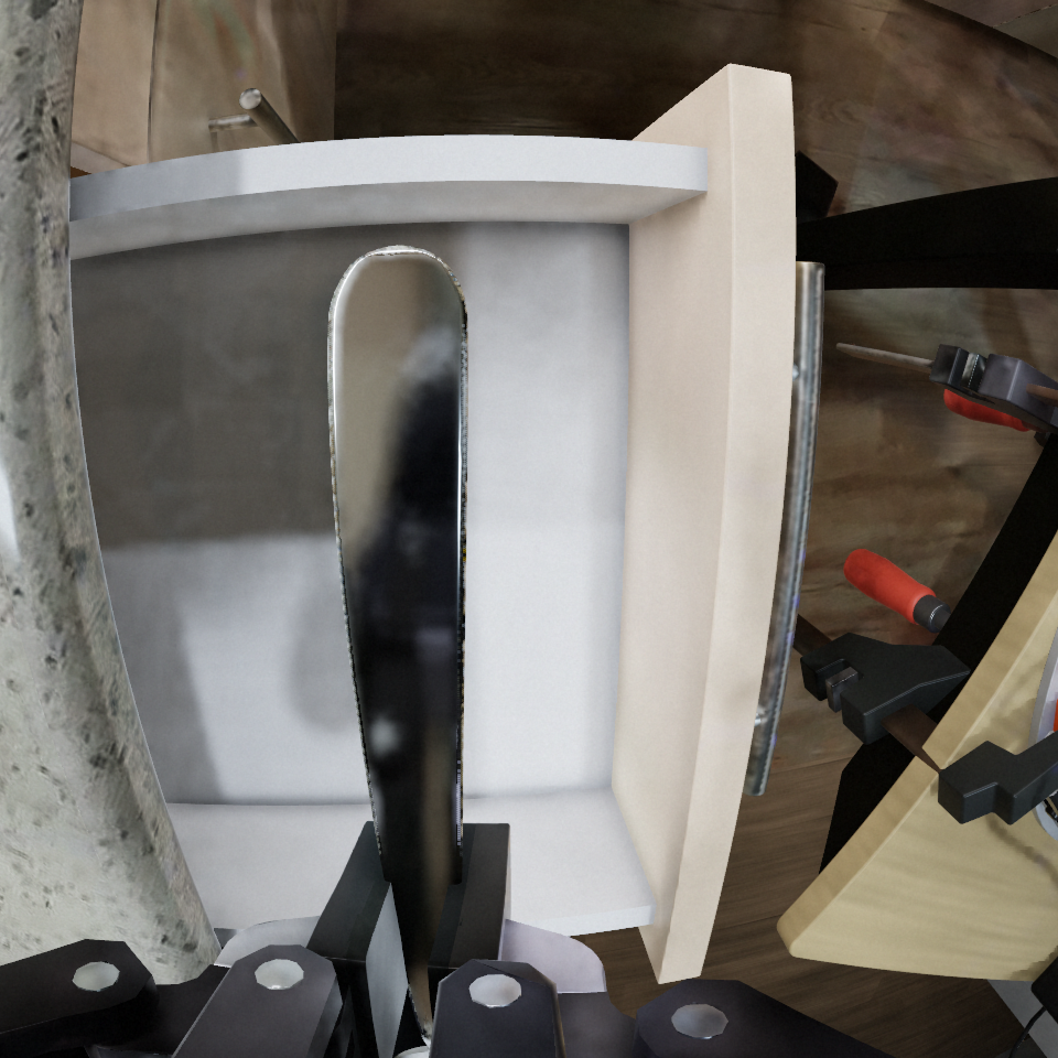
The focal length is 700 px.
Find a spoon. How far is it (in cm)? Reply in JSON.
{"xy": [403, 457], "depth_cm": 6.7}
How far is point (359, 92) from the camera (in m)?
0.82
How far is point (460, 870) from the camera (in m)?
0.08
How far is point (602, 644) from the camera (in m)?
0.29
